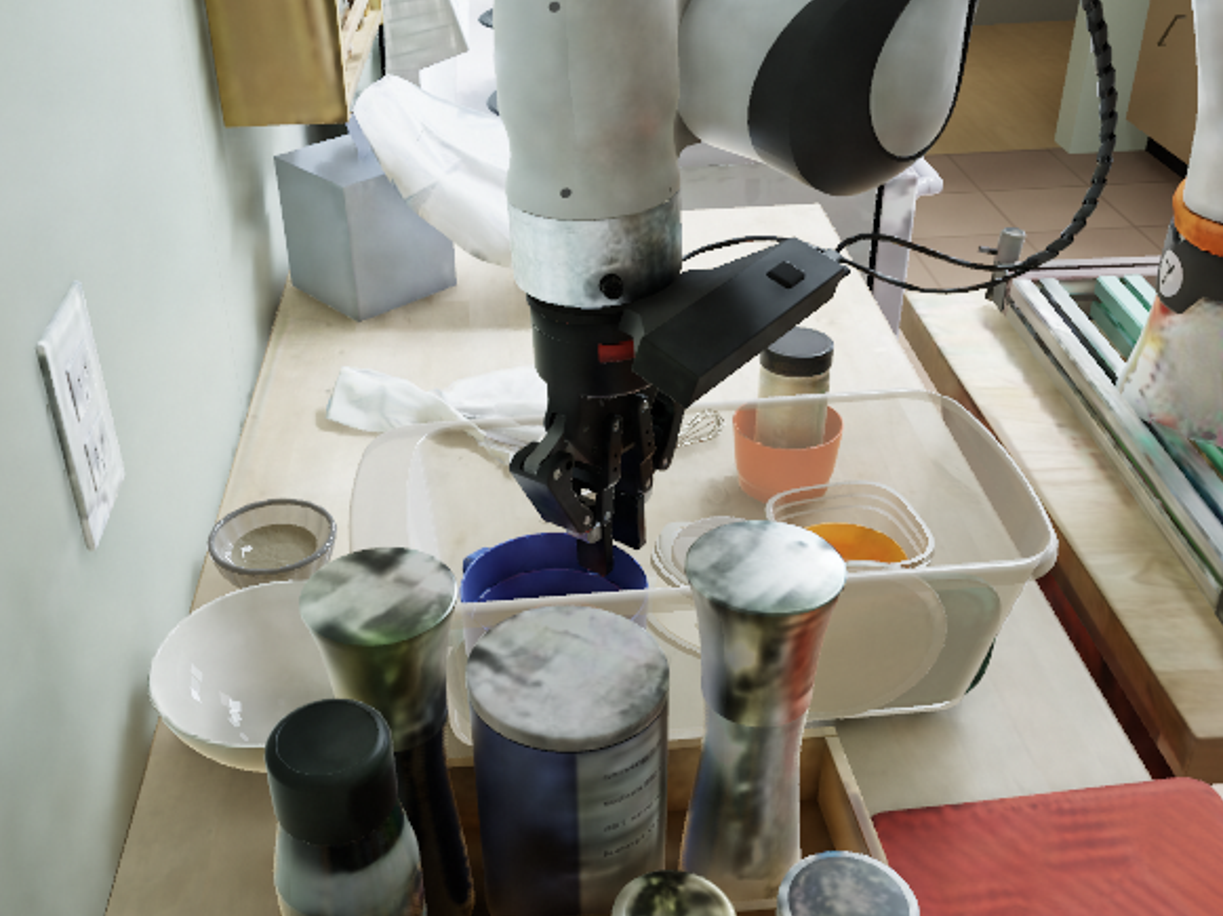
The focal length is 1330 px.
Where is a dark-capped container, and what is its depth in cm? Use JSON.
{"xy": [333, 750], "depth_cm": 47.5}
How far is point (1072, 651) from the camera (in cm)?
77.8
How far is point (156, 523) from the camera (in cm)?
78.7
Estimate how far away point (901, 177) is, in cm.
158.2
